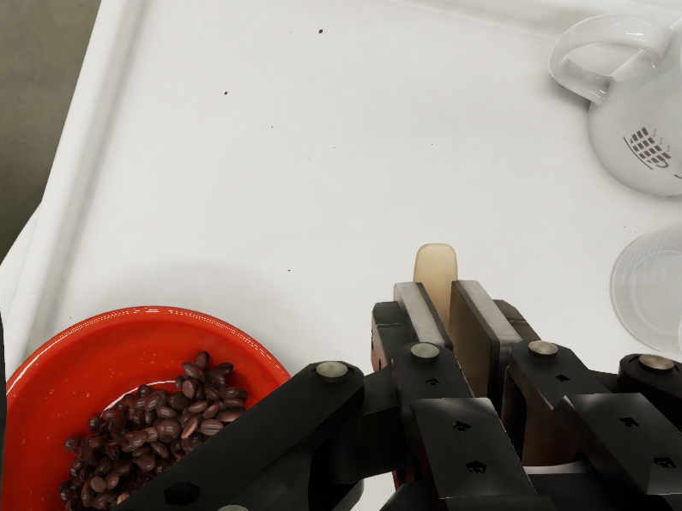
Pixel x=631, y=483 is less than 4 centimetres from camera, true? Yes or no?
No

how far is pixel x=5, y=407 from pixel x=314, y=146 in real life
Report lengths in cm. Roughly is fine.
31

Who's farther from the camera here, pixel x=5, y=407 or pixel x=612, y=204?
pixel x=612, y=204

